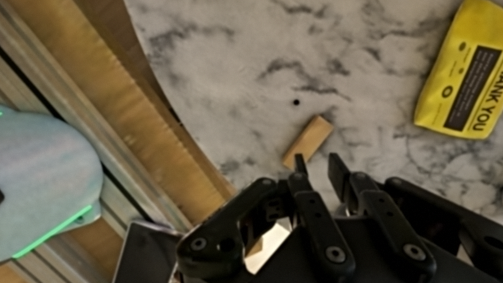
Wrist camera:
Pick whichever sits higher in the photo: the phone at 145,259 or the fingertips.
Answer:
the fingertips
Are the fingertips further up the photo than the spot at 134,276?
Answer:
yes
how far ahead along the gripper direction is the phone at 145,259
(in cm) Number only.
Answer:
9.2
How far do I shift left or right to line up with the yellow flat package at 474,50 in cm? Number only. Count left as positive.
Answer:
-18.9
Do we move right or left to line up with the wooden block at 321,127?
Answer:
right
